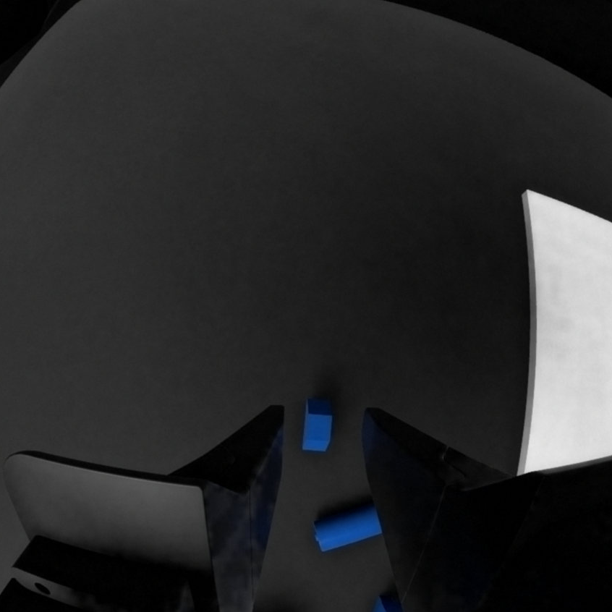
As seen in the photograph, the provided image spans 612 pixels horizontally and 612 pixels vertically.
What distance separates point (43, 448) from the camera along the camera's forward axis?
0.475 ft

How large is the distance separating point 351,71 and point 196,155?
11.8cm

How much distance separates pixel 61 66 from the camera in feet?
0.692

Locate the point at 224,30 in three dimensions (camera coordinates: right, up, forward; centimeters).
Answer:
(-5.7, 20.7, 22.0)

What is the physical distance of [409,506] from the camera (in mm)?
68

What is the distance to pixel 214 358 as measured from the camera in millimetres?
162

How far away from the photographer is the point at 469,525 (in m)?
0.047

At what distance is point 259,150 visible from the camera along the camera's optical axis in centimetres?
19.1

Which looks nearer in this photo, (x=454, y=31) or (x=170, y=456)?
(x=170, y=456)

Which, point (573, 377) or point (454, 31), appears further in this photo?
point (454, 31)

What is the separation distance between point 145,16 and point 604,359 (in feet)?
1.363

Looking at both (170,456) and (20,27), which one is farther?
(170,456)

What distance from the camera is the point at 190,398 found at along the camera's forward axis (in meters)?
0.157

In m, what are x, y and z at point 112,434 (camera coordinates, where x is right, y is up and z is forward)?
(-0.090, -0.060, 0.150)

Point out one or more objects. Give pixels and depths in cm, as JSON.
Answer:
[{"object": "blue rectangular block", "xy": [315, 424], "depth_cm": 13.2}, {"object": "thin blue rod", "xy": [370, 526], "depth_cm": 13.3}]

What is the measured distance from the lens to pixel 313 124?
19.7cm

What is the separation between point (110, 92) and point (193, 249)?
14.6 centimetres

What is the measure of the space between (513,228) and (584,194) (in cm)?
8.2
